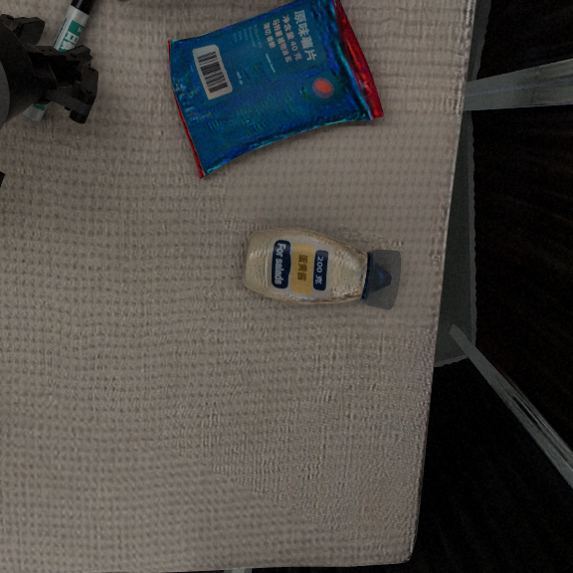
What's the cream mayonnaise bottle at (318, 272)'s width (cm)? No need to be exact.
Approx. 7cm
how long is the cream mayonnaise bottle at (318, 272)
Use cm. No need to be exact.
Approx. 12cm
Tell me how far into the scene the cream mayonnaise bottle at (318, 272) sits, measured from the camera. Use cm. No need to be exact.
Approx. 57cm
